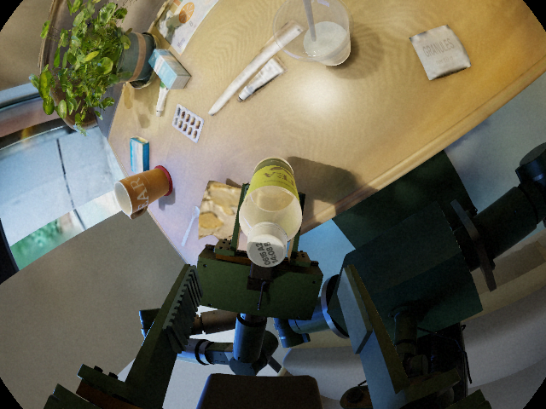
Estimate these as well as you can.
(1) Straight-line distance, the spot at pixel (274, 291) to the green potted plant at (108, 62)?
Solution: around 48.9cm
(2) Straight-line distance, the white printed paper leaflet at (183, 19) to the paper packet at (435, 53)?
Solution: around 48.1cm
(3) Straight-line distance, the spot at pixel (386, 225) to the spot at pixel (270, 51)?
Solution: around 72.9cm
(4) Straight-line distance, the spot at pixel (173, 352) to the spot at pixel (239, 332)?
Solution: around 21.6cm
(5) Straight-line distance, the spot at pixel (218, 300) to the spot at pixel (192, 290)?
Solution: around 16.3cm
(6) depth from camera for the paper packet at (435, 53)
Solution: around 20.0cm
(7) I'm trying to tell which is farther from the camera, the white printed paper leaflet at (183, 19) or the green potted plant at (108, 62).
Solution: the white printed paper leaflet
